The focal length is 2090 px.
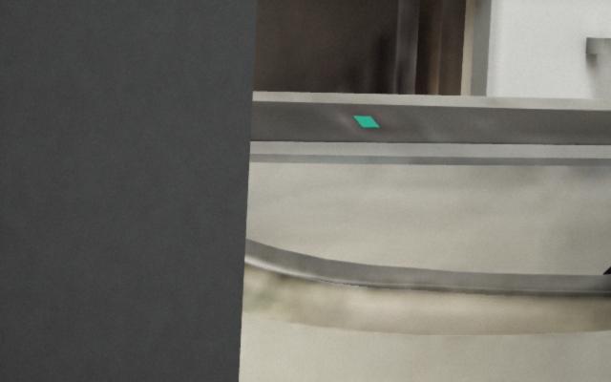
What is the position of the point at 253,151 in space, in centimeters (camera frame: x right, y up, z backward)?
(-2.5, 1.9, -98.7)

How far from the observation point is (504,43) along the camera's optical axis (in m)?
1.631

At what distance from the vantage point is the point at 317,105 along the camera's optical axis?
3.446ft

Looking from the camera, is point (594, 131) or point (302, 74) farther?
point (302, 74)

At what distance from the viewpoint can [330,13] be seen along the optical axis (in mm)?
1697

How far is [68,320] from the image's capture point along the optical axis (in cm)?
46.3

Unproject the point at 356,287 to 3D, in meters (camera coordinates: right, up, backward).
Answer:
(0.025, -0.047, -1.009)

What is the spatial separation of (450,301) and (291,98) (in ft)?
0.443

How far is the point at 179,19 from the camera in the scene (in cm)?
47.7

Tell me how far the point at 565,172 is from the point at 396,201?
11.7 centimetres

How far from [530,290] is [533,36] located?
601mm

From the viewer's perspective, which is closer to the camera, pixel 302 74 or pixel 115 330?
pixel 115 330

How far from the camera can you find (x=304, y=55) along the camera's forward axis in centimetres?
172.2

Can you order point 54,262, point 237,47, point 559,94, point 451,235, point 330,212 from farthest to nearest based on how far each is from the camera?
point 559,94, point 451,235, point 330,212, point 237,47, point 54,262

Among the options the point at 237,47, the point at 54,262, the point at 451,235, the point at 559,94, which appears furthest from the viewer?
the point at 559,94

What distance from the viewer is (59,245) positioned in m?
0.460

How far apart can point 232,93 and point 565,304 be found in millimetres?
637

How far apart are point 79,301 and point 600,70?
50.59 inches

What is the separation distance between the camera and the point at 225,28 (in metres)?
0.486

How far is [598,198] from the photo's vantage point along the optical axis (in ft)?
3.842

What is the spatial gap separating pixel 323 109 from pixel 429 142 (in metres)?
0.061

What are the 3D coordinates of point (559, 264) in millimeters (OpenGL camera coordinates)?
(146, -42, -1198)
